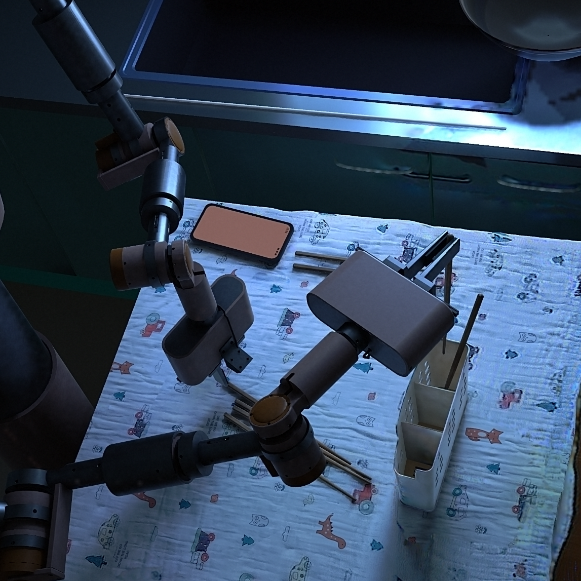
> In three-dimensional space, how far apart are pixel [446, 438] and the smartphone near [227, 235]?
Approx. 1.8 ft
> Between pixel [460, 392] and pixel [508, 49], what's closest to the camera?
Pixel [460, 392]
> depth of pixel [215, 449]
Approx. 3.8 ft
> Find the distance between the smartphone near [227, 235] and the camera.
Approx. 5.8 ft
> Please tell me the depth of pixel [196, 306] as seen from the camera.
Approx. 4.6 ft
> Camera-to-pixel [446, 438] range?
Approx. 4.7 ft
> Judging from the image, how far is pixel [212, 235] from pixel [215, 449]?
Approx. 2.2 ft
